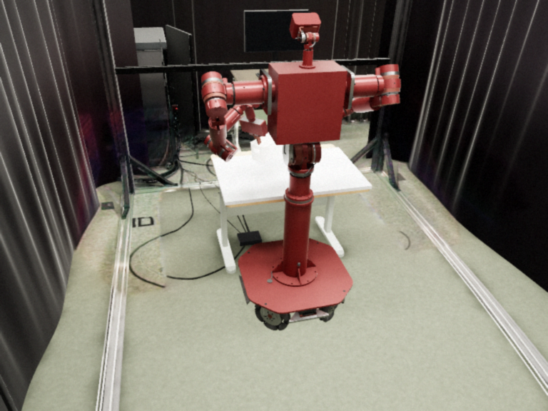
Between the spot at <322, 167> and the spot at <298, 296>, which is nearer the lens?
That's the spot at <298, 296>.

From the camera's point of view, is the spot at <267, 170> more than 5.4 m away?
No.

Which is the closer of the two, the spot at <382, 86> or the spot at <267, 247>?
The closer one is the spot at <382, 86>.

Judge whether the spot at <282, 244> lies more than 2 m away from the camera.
Yes.

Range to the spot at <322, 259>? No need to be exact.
Close to 2.5 m.

